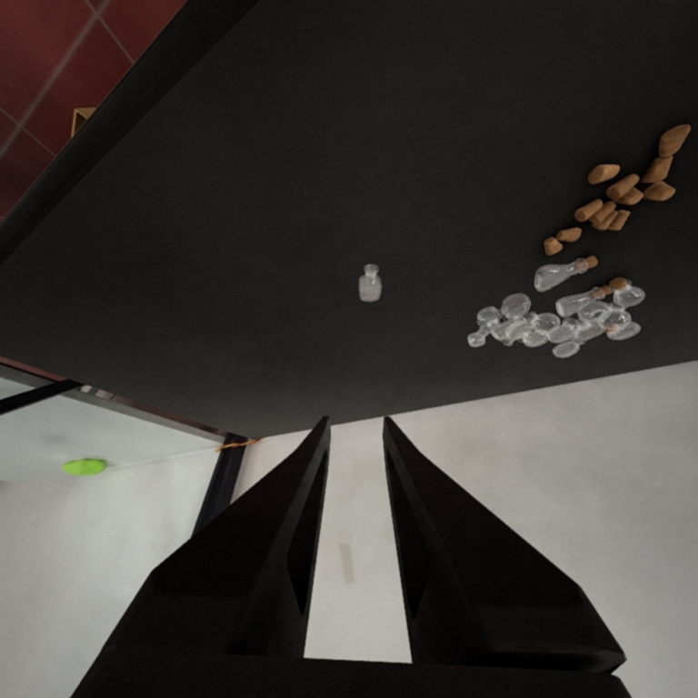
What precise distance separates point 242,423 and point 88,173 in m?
0.365

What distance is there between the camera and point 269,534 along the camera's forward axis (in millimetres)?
42

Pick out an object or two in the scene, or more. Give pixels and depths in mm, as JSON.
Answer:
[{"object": "flask bottle", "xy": [564, 271], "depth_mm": 144}, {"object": "clear bottle", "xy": [373, 285], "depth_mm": 145}, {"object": "round bottle", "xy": [540, 324], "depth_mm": 179}]

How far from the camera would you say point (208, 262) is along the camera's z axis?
0.474ft

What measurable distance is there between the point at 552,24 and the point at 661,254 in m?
0.168

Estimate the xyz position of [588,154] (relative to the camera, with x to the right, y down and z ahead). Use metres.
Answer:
(0.120, -0.097, 0.104)

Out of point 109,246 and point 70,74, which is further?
point 70,74

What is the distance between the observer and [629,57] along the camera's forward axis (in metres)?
0.082

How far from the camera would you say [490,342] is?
8.52 inches

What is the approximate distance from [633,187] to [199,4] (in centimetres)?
21.1

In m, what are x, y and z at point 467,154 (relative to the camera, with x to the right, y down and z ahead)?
(0.059, -0.097, 0.103)

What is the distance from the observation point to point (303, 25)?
2.98 inches

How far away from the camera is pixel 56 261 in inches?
5.60

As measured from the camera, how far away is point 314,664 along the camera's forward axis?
0.027 m

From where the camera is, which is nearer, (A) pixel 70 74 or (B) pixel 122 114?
(B) pixel 122 114

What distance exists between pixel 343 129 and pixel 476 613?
0.156m

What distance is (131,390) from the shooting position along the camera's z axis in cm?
28.3

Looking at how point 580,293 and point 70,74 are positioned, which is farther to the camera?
point 70,74
